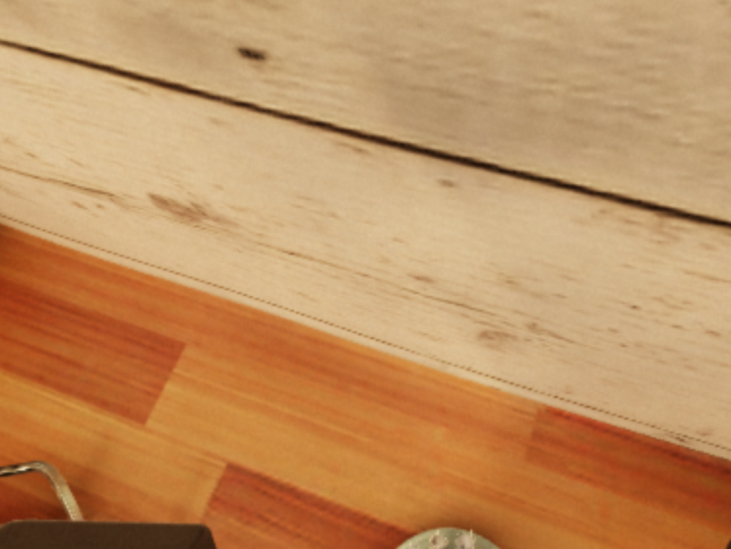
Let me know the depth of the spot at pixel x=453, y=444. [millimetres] 168 mm
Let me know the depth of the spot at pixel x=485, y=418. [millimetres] 170 mm
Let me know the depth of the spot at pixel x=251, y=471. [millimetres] 175 mm
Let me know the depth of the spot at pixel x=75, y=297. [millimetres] 208 mm
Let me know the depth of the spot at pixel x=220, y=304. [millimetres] 198 mm
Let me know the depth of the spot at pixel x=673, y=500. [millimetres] 153 mm
